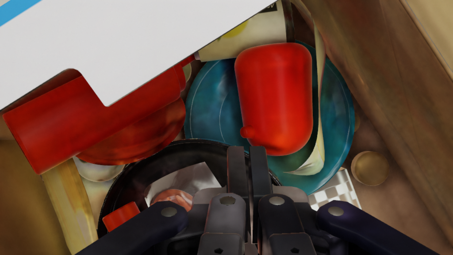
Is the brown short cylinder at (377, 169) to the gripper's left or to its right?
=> Right
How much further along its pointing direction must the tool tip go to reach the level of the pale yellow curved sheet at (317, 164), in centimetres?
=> About 6.3 cm
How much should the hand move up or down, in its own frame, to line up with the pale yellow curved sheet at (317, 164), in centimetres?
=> Down: 3.4 cm
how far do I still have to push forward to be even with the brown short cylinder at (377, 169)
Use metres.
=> About 0.074 m
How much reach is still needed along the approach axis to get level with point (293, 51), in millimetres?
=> About 74 mm
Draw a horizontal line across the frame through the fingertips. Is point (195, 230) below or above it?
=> Below
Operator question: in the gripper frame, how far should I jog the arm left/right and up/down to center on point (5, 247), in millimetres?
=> Left: 117 mm; down: 57 mm
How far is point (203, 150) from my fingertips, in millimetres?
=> About 85 mm
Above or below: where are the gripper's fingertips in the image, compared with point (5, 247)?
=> Above
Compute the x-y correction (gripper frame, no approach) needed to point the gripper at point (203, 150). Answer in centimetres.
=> Left: 2.2 cm; down: 3.3 cm
